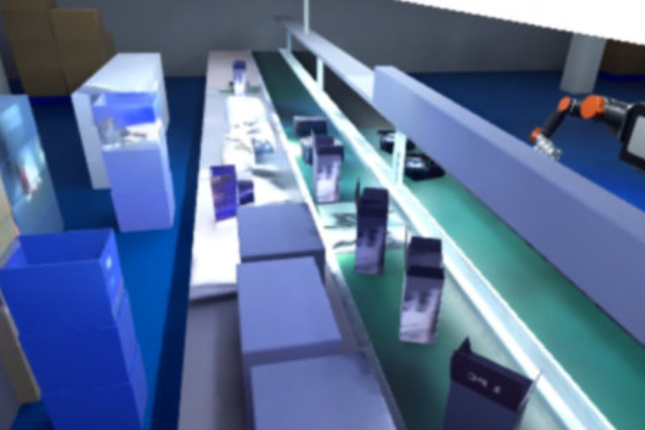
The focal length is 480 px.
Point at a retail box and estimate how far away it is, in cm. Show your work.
Location: (485, 393)
Edge pixels: (448, 393), (521, 420)
Span in the image = sqrt((521 - 448)^2 + (420 - 393)^2) = 78 px
Physical span ≈ 18.2 cm
Distance = focal length * physical span / span in the image = 480 * 18.2 / 78 = 112.0 cm
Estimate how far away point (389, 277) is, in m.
1.98
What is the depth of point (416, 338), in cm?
162.4
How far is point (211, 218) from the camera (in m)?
2.38
